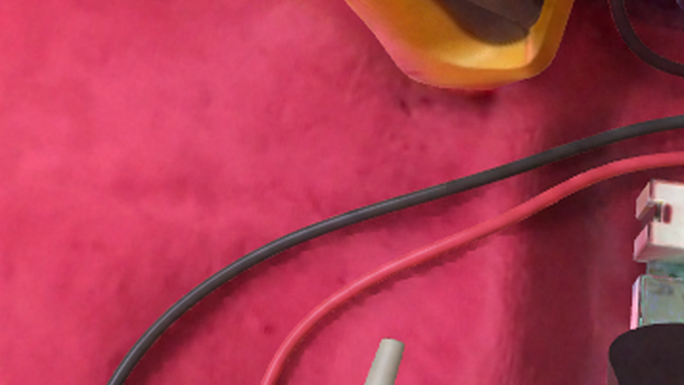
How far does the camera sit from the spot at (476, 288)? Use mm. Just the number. 248
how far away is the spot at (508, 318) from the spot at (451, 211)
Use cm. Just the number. 2.8
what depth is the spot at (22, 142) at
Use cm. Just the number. 26.8
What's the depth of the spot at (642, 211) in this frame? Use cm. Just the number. 26.2
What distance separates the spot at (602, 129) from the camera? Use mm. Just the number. 275
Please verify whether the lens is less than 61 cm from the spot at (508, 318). yes
